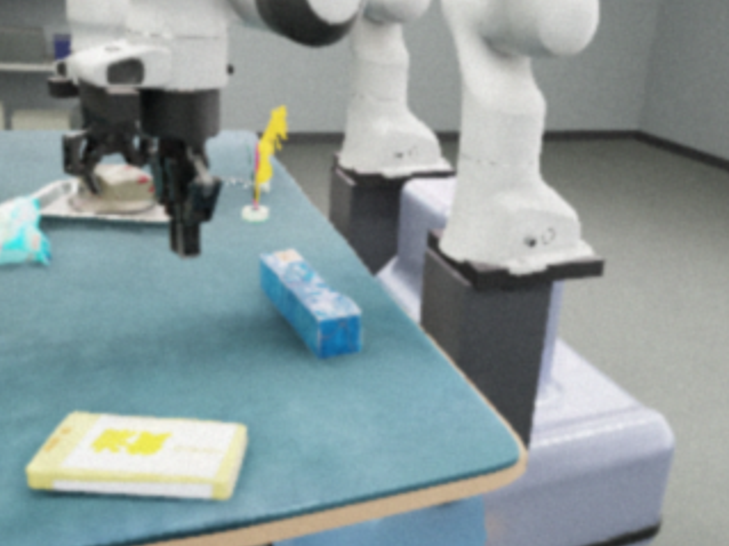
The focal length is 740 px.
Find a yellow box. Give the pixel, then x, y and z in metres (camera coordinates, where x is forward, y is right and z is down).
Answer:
[94, 451], at (0.598, -0.204, 0.136)

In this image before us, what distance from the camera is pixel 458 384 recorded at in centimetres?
73.9

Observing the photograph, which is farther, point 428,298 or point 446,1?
point 428,298

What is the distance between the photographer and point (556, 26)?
2.708 ft

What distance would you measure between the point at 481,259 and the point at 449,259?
6.7 centimetres

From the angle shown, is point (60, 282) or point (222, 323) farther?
point (60, 282)

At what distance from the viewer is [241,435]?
620mm

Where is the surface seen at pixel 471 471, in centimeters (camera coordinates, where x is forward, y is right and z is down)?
(61.3, 9.0, 16.5)

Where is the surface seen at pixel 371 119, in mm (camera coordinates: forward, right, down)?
(1407, 15, -291)

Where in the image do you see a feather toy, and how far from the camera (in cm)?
(254, 215), 117.5 cm

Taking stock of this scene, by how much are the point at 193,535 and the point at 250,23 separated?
45.9cm

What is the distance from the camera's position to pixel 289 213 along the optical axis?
4.034ft

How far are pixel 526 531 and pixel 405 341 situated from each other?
23.62 inches

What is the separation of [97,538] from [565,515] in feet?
3.05

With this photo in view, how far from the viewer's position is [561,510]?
1.25 m

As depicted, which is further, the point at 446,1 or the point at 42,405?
the point at 446,1

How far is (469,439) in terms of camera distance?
65.2 cm

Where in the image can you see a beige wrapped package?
(126, 190)

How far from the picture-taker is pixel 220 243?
3.564 feet

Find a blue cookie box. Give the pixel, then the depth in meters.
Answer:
[330,318], 0.761 meters

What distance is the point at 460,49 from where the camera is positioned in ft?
3.16
